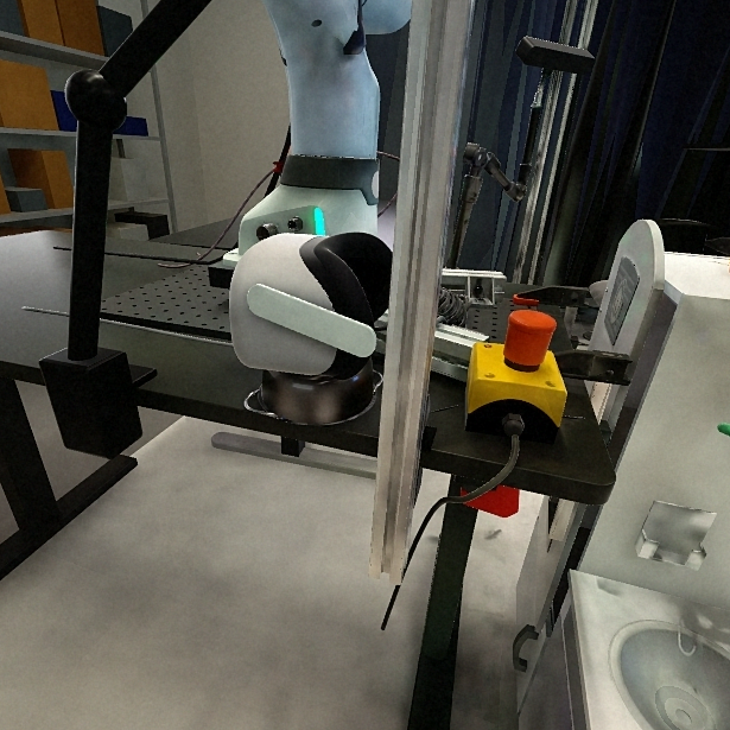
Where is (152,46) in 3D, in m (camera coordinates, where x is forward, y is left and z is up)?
(0.298, 0.143, 0.213)

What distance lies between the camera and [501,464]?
1.140ft

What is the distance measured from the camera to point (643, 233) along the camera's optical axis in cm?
50.8

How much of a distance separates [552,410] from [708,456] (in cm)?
25.3

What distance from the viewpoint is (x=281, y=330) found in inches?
12.64

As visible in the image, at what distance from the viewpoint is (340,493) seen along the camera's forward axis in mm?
1328

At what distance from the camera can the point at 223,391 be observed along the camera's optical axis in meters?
0.430

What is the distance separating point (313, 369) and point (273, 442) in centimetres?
120.7

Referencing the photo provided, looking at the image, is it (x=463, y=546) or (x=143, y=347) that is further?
(x=463, y=546)

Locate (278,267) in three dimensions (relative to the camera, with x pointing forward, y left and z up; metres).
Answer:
(0.323, 0.063, 0.071)

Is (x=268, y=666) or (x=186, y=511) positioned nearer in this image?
(x=268, y=666)

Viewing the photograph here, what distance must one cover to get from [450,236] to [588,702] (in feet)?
3.941

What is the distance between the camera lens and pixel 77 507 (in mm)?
1167

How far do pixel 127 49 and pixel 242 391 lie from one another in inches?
10.83

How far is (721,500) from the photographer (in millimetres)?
490

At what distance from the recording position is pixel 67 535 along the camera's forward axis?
113.4 centimetres

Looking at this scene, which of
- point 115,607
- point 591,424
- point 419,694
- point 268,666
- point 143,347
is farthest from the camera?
point 115,607

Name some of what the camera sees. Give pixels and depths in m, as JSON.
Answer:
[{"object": "emergency stop button", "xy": [519, 369], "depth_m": 0.371}, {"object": "white rounded panel", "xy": [617, 329], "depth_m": 0.526}, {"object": "headset", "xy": [273, 290], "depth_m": 0.306}]
